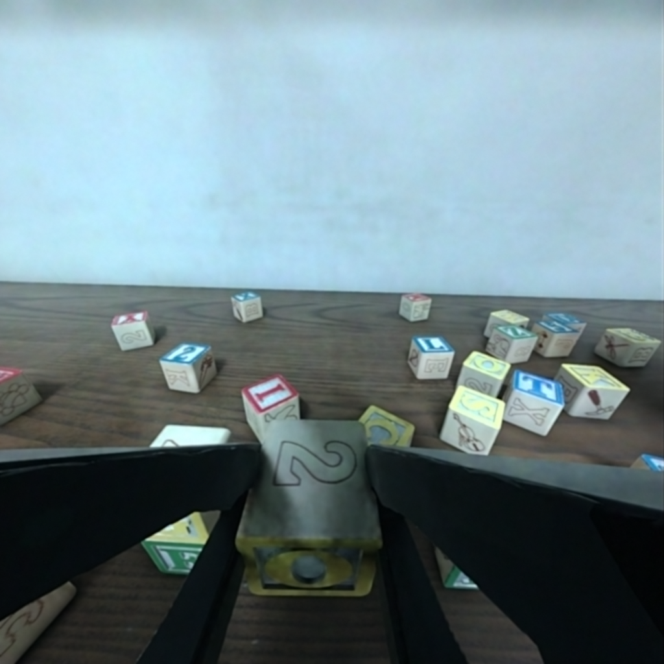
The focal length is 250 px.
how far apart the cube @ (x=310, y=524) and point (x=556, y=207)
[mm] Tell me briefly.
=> About 547 millimeters.
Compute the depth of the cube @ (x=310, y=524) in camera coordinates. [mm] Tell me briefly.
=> Approximately 51 millimeters.
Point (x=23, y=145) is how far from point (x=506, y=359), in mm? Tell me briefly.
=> 725 millimeters or so.
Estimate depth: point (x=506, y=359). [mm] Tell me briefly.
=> The camera is 264 millimeters from point (x=506, y=359).
